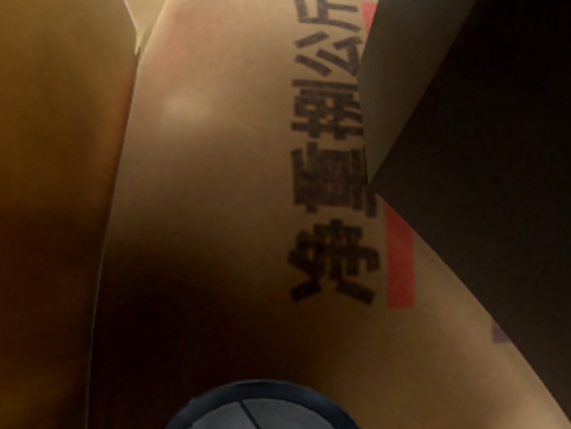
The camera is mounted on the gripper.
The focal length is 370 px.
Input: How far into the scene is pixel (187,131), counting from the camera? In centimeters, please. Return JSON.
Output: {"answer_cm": 26.2}
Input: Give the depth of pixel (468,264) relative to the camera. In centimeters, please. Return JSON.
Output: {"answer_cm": 18.6}
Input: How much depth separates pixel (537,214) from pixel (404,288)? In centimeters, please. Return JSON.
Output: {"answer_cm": 11.1}
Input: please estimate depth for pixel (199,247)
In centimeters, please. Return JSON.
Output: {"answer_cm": 23.5}
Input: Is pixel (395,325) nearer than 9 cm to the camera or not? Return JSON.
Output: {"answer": false}
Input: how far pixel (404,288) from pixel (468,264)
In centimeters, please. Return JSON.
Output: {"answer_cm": 5.6}
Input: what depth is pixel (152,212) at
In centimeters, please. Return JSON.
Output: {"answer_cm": 24.1}
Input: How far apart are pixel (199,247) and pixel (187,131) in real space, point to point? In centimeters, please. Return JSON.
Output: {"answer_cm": 9.0}
